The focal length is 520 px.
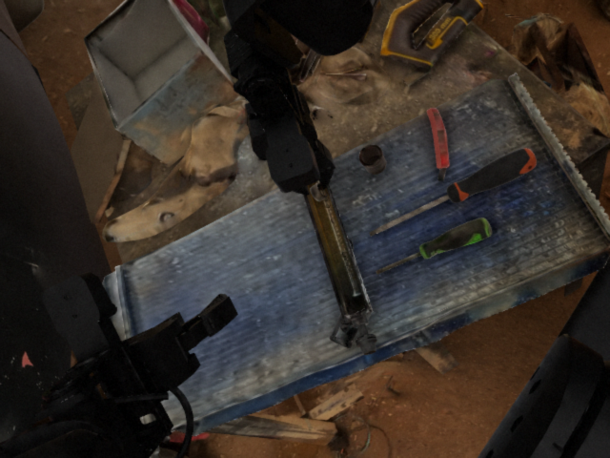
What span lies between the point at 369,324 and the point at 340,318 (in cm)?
4.9

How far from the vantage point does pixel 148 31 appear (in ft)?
3.737

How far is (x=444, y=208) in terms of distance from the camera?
753mm

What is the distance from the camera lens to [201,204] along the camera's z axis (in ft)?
3.216

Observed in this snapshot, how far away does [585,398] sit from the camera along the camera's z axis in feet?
0.581

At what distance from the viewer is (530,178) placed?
0.724 metres

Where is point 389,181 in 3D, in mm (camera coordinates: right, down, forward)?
(129, -72, 799)

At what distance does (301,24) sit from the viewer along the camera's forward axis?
1.644 ft

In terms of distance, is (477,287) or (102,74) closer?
(477,287)

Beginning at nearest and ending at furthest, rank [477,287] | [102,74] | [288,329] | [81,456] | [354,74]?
[81,456] → [477,287] → [288,329] → [354,74] → [102,74]

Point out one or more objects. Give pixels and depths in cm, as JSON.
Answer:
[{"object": "crumpled beige cloth", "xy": [210, 174], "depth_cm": 97.2}]

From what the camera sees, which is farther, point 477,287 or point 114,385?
point 477,287

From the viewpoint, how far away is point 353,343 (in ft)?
2.438

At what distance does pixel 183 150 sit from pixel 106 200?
0.181 meters

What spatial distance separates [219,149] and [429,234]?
446 millimetres

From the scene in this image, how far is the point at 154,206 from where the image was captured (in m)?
0.995

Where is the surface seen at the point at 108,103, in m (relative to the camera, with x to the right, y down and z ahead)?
(-0.364, -0.232, 0.969)

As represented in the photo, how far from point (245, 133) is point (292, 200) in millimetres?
228
